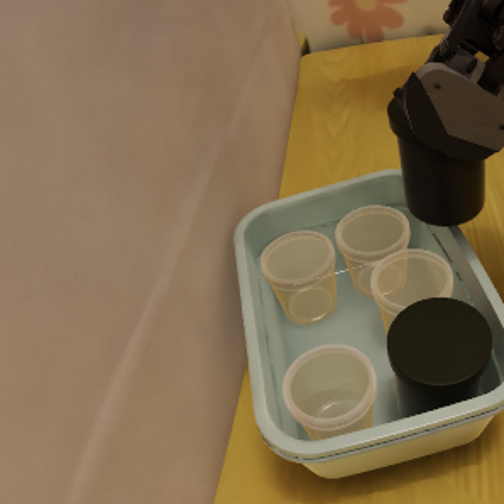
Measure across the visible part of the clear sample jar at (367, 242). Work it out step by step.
True size ≈ 6.0 cm
Edge pixels: (348, 272), (391, 208)
Size in pixels = sqrt((391 - 348)^2 + (272 - 208)^2) = 77 px
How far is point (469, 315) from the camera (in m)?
0.274
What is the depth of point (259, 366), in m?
0.300
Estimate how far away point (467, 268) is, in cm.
29.8
